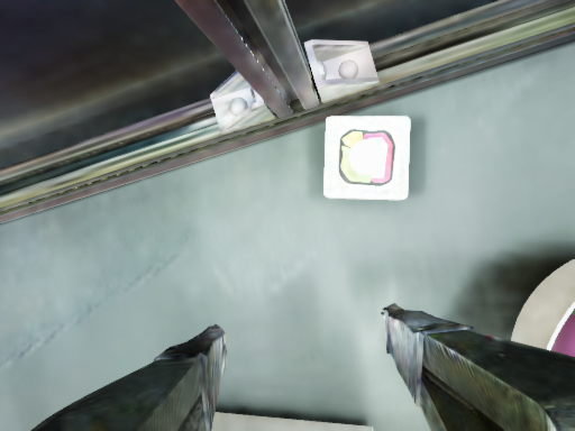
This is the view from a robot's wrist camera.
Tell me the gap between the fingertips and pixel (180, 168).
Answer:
Pixel (180, 168) is 12.5 cm away.
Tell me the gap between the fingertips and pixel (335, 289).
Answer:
Pixel (335, 289) is 8.2 cm away.
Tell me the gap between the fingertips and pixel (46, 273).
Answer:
Pixel (46, 273) is 17.3 cm away.
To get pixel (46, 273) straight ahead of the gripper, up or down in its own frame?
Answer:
In the gripper's frame, the vertical direction toward pixel (46, 273) is down.
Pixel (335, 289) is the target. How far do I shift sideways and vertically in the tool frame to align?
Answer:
Move the gripper 2.3 cm right and 3.2 cm down.
